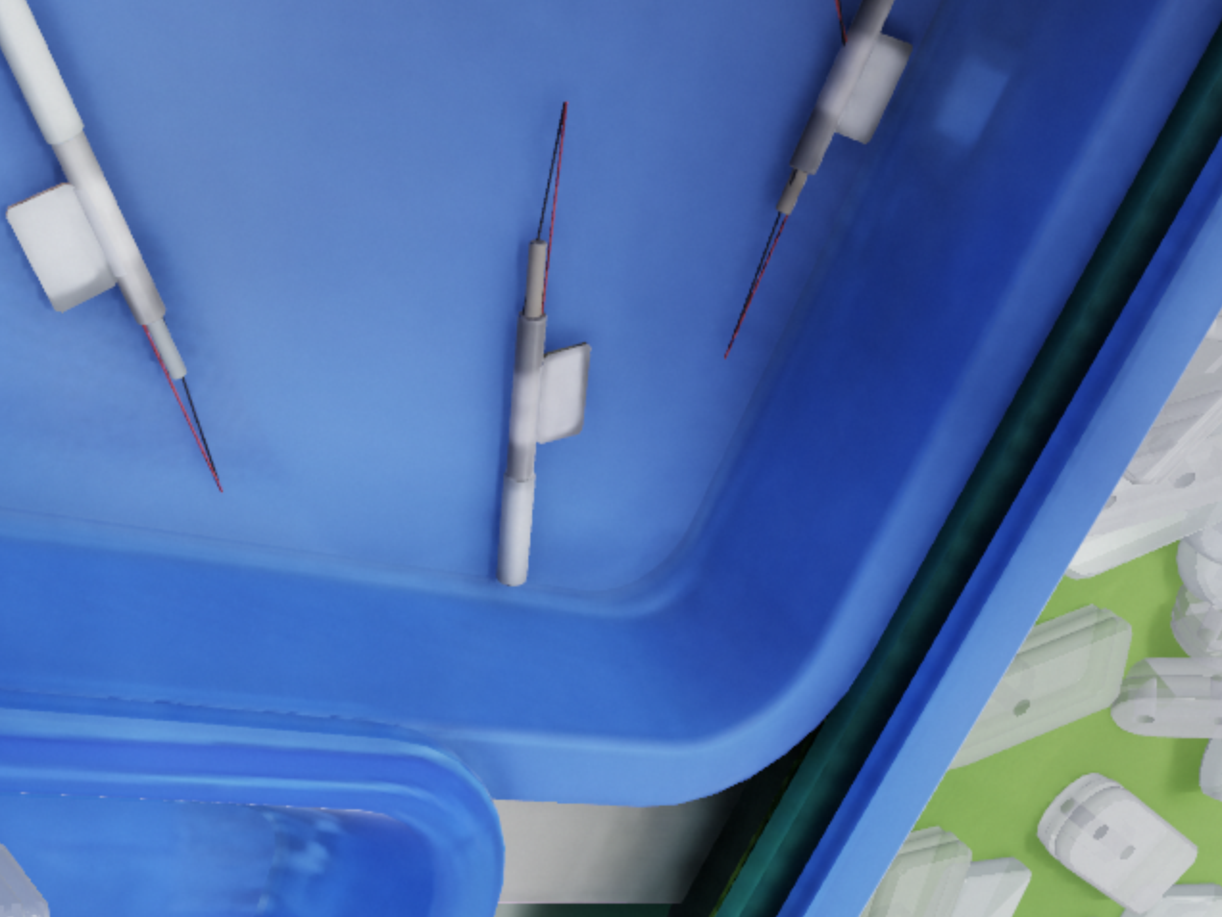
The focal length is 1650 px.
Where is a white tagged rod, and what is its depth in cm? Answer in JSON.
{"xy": [97, 245], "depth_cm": 21.8}
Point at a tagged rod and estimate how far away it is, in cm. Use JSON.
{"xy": [865, 68], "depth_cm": 25.6}
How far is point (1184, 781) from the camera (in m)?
0.383
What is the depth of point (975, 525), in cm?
28.1
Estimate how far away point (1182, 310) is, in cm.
25.5
